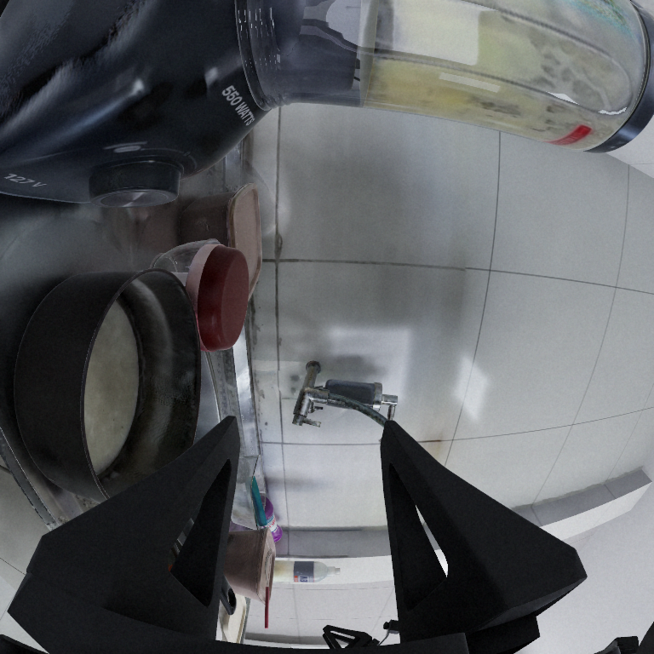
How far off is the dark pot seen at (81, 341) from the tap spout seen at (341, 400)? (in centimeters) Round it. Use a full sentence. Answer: The direct distance between the tap spout seen at (341, 400) and the dark pot seen at (81, 341) works out to 51 cm.
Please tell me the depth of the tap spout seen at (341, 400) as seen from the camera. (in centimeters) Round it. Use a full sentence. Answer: Along the camera's viewing axis, the tap spout seen at (341, 400) is 60 cm out.
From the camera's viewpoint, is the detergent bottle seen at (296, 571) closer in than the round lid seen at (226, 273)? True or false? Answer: False
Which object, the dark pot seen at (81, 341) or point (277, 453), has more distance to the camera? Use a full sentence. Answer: Comparing how far the dark pot seen at (81, 341) and point (277, 453) are from the camera, the farther is point (277, 453).
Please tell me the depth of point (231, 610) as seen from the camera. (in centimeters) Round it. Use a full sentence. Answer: Point (231, 610) has a depth from the camera of 23 cm.
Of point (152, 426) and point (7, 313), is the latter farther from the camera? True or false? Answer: False
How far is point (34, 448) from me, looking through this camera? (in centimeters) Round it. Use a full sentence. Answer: The distance between the camera and point (34, 448) comes out to 13 cm.
